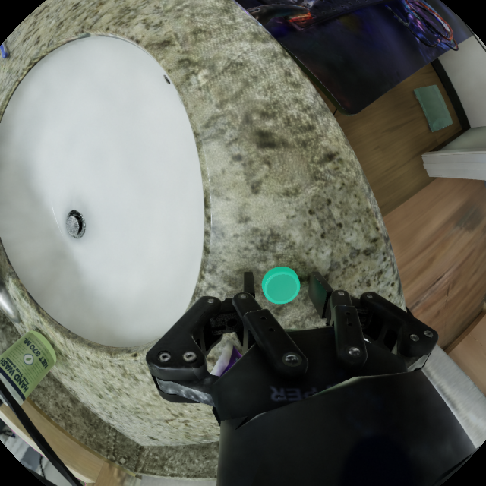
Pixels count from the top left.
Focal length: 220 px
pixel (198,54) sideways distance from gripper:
6.7 cm left
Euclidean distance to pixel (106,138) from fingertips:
32.9 cm
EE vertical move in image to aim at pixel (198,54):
up
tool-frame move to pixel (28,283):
39.9 cm left, then 5.5 cm down, then 4.8 cm forward
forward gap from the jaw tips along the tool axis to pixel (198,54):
0.8 cm
